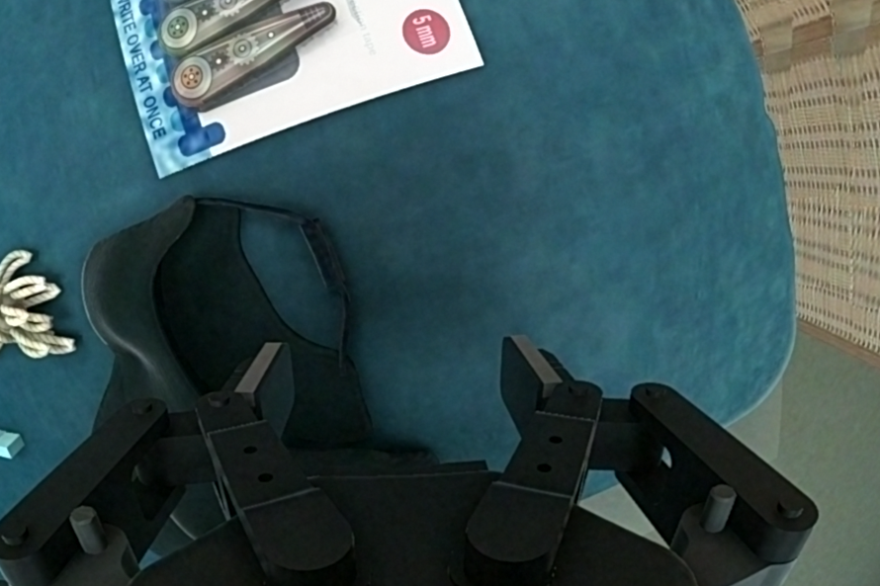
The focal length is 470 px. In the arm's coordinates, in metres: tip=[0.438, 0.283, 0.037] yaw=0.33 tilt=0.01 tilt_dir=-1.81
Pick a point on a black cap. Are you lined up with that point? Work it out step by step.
Black cap: at (330, 404)
Going straight down, the gripper lands at: (393, 294)
Error right in the picture ≈ -0.034 m
Error up in the picture ≈ -0.056 m
Picture right, in the arm's axes = (cos(yaw), sin(yaw)) = (cos(0.33), sin(0.33)) = (0.946, 0.324)
Picture up, in the arm's axes = (-sin(yaw), cos(yaw)) = (-0.324, 0.946)
Move = error right × picture right + error up × picture up = -0.034 × (0.946, 0.324) + (-0.056) × (-0.324, 0.946) = (-0.014, -0.064) m
Target = tip + move = (0.438, 0.283) + (-0.014, -0.064) = (0.424, 0.219) m
Length of the move = √((-0.014)² + (-0.064)²) = 0.066 m
Lined up (within 0.02 m)? 0.066 ≥ 0.02, so no
